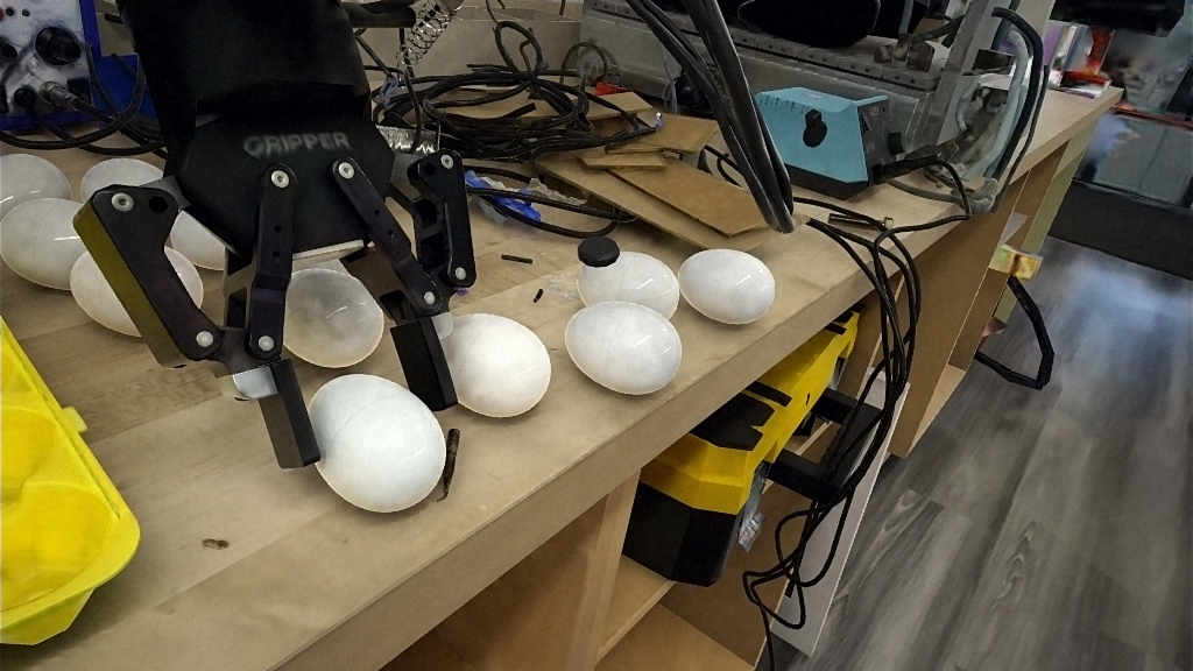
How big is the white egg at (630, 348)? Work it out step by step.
Actual size ≈ 6.0 cm
Edges: (566, 327), (679, 364)
Size in pixels = √((679 − 566)² + (364 − 327)²) = 119 px
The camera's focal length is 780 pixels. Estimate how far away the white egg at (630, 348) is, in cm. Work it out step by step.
Depth = focal length × actual size ÷ size in pixels = 780 × 6.0 ÷ 119 = 39.3 cm
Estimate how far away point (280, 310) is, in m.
0.265
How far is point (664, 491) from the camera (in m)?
0.667
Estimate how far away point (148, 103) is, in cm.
61.3
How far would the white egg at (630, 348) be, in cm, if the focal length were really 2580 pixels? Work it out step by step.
Depth = focal length × actual size ÷ size in pixels = 2580 × 6.0 ÷ 119 = 130.1 cm
